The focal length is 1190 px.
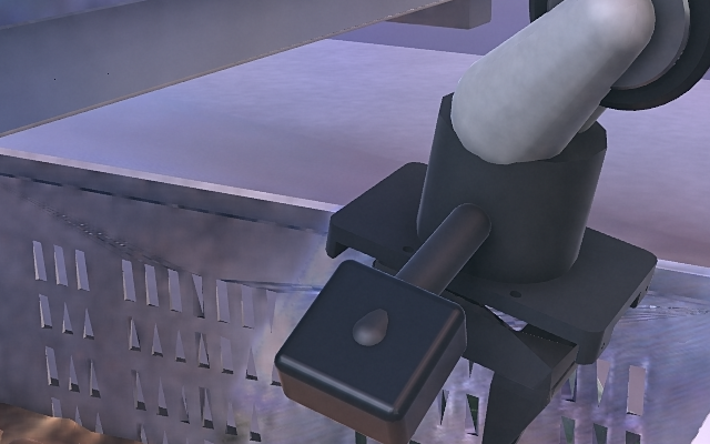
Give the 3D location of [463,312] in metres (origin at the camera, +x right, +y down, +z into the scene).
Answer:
(0.031, 0.026, 0.338)

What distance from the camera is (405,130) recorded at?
74.11 inches

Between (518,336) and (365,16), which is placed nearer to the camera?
(518,336)

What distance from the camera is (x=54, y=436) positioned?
757mm

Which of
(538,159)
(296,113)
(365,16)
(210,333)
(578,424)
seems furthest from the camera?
(296,113)

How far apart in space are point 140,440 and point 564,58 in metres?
0.497

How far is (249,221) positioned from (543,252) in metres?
0.300

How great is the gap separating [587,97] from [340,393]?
109 mm

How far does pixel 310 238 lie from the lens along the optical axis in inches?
25.28

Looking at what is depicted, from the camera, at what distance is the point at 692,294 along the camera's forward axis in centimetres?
54.6

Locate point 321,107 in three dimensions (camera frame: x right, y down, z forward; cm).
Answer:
(-5.7, -19.4, 203.2)

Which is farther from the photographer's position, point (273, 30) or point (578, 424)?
point (578, 424)

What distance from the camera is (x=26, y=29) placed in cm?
33.5

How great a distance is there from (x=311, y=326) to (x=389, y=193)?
4.07 inches

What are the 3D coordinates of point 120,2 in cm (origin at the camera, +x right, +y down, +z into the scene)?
(-6.4, -6.0, 33.6)

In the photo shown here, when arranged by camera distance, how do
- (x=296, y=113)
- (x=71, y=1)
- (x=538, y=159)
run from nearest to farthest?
(x=71, y=1) < (x=538, y=159) < (x=296, y=113)

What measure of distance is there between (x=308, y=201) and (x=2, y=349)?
0.262 meters

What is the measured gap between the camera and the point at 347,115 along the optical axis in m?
1.973

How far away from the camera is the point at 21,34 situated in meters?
0.334

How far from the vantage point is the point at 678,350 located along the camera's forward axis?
1.816ft

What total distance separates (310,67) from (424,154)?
2.136 ft

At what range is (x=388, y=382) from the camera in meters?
0.325

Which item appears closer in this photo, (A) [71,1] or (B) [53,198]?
(A) [71,1]
